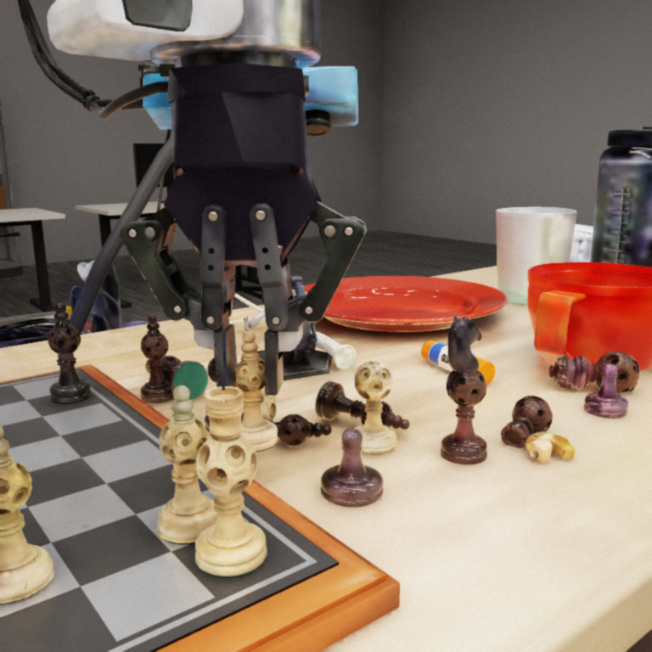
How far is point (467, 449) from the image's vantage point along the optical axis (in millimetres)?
414

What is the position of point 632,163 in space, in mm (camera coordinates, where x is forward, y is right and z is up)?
(733, 339, 179)

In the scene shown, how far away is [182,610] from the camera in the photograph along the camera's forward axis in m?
0.254

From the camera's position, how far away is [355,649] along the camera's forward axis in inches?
10.29

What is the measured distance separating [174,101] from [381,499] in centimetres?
24.2

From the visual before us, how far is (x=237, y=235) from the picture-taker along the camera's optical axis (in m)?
0.355

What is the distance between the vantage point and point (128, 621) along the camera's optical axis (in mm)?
248

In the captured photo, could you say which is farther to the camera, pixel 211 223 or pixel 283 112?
pixel 211 223

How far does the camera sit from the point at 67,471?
36.6 centimetres

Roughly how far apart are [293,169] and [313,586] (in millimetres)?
202

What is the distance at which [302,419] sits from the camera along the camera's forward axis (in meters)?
0.437

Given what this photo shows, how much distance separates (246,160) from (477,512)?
221mm

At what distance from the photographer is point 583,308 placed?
566mm

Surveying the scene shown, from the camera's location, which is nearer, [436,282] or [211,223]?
[211,223]

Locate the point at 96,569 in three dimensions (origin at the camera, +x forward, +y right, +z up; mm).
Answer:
(279, -97, -102)

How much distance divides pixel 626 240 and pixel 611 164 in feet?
0.289

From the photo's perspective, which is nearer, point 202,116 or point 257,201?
point 202,116
